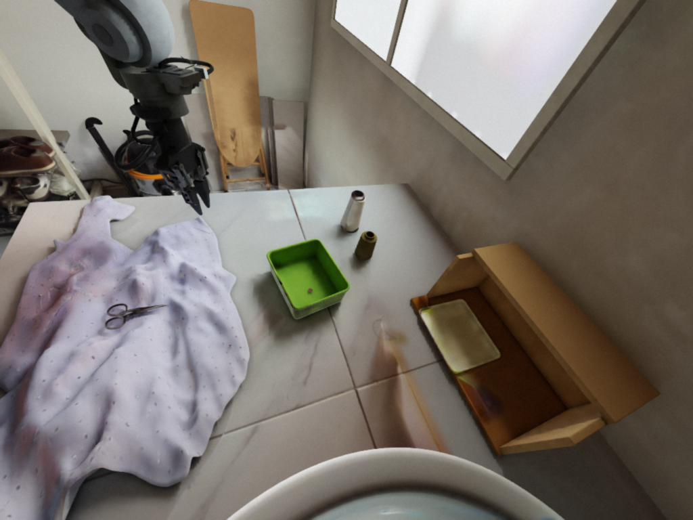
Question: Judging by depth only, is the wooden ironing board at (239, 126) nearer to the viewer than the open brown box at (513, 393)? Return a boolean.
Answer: False

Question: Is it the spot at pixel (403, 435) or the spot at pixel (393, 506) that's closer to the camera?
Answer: spot at pixel (393, 506)

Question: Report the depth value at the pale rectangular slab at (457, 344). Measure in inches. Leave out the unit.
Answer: 21

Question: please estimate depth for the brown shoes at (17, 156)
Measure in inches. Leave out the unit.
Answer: 45

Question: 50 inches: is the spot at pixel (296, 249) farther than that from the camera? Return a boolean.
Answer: False

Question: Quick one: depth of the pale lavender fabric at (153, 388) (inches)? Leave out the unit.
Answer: 15

